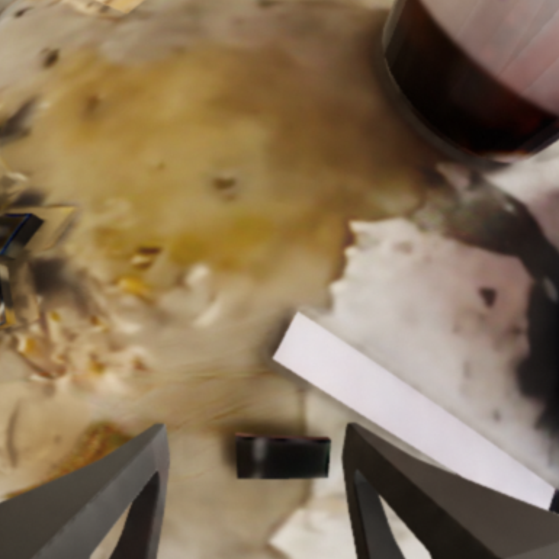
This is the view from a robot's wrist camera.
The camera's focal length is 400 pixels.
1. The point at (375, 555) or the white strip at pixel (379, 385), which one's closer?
I'd say the point at (375, 555).
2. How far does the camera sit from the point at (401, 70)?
Roughly 143 mm.
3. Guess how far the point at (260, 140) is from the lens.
Roughly 150 mm.
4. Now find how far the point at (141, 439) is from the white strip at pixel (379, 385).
Approximately 82 mm.
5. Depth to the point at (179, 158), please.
Maybe 146 mm.
